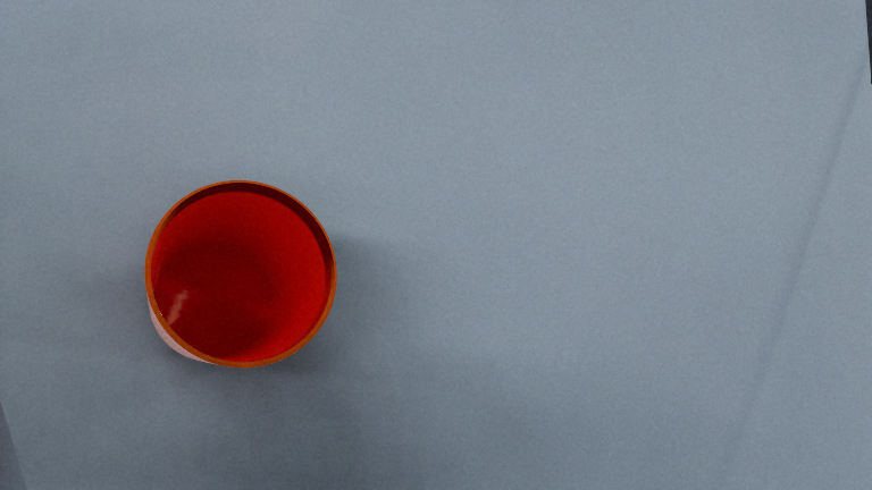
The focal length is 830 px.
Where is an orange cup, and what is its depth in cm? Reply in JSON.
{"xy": [251, 276], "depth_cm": 37.3}
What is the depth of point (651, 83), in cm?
49.3
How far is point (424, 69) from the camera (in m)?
0.433
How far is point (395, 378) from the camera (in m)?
0.394
